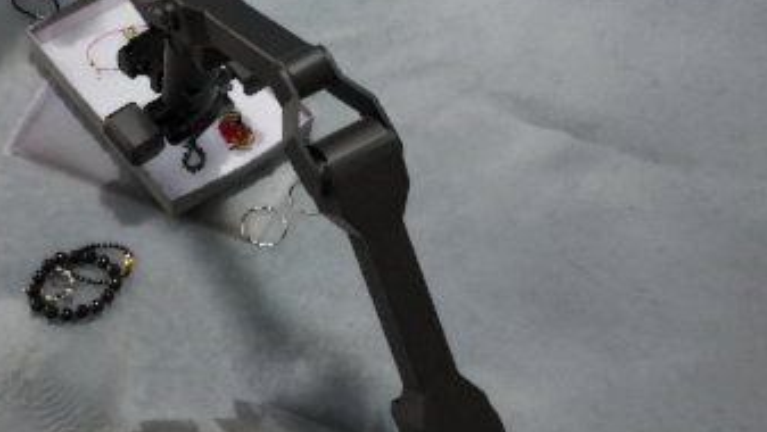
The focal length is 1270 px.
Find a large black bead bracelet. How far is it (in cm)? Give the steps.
Pixel: (89, 258)
Edge pixels: (27, 286), (120, 286)
Span in pixels = 120 - 27 = 93 px
True span ~ 9.4 cm
Distance = focal length * true span / span in pixels = 1270 * 9.4 / 93 = 128.4 cm
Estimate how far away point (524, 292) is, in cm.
133.9
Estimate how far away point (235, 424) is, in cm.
124.3
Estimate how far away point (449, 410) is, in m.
1.072
